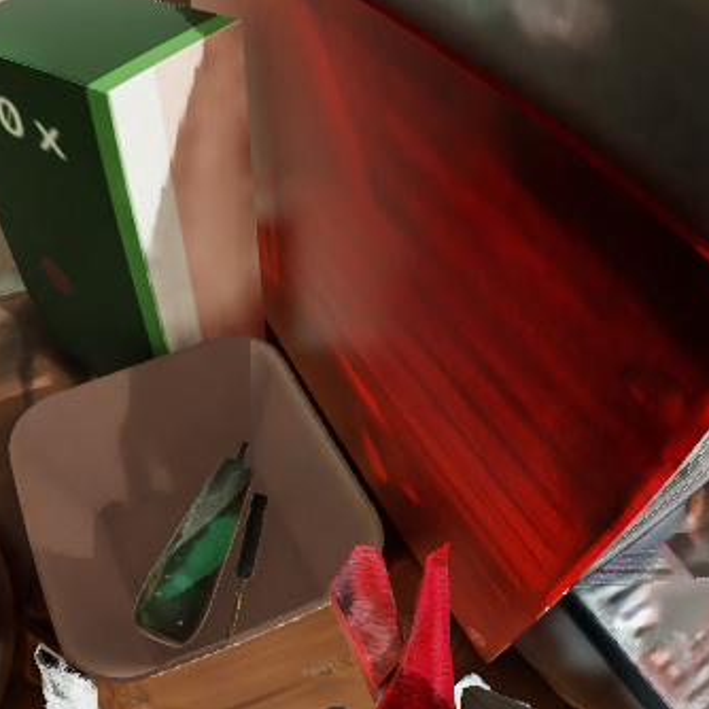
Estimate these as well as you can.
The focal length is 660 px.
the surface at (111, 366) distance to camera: 27 centimetres
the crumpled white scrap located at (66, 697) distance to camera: 19 centimetres
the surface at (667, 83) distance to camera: 8 centimetres
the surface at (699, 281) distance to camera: 8 centimetres
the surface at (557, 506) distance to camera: 14 centimetres
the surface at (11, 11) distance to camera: 18 centimetres
